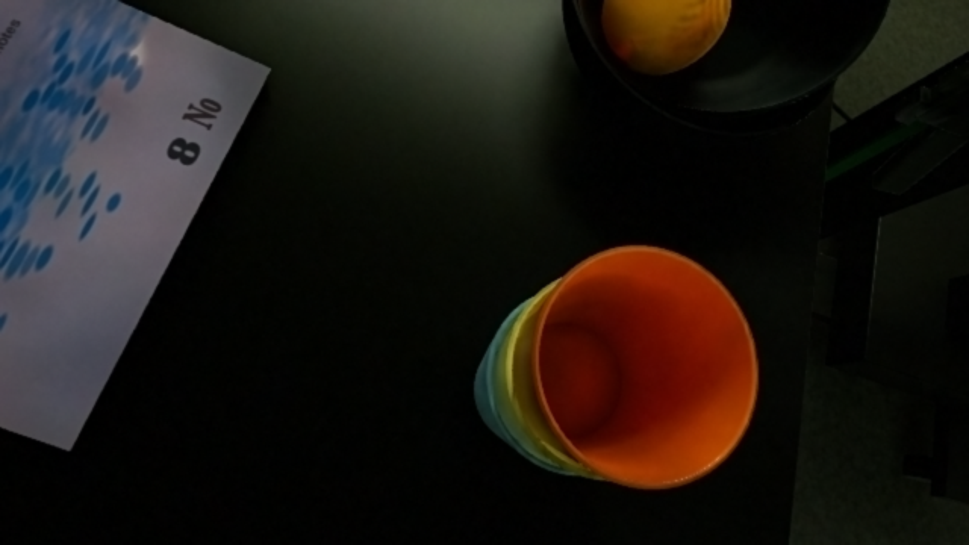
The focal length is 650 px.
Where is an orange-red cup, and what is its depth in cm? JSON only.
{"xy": [632, 338], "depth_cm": 27.4}
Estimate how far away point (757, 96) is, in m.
0.383
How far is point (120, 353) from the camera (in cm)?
29.8
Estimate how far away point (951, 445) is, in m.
1.138
